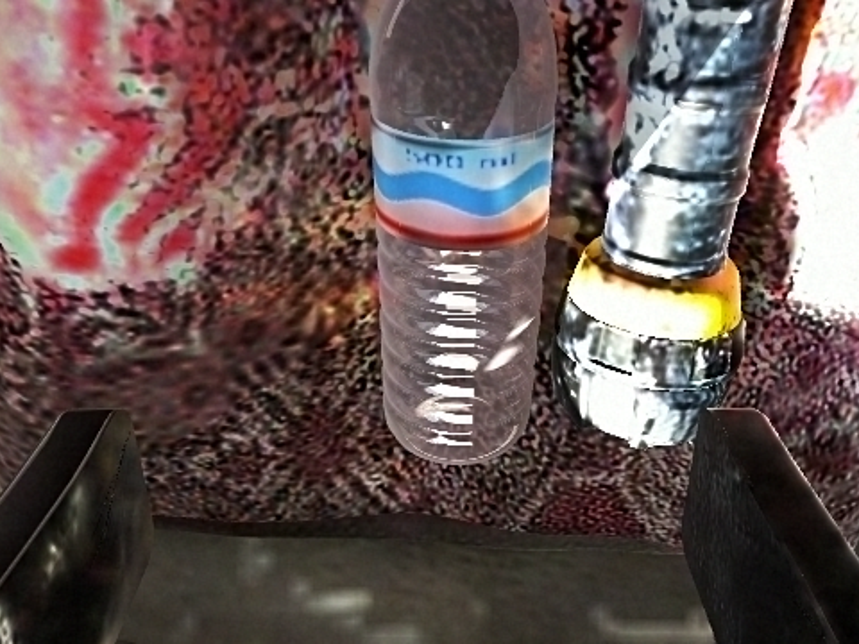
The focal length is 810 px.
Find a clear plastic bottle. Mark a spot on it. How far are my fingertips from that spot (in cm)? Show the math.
Where the fingertips would meet: pixel (416, 437), depth ≈ 10.6 cm
Clear plastic bottle: pixel (442, 374), depth ≈ 28.8 cm
Forward = object depth - fingertip depth = 28.8 - 10.6 = 18.2 cm
Right of the fingertips ≈ 0.3 cm
Down from the fingertips ≈ 0.4 cm
Total distance = √(forward² + right² + down²) = √(18.2² + 0.3² + 0.4²) = 18.2 cm
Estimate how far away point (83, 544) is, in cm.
8.1
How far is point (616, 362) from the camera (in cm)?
27.0
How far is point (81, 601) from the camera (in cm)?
8.0
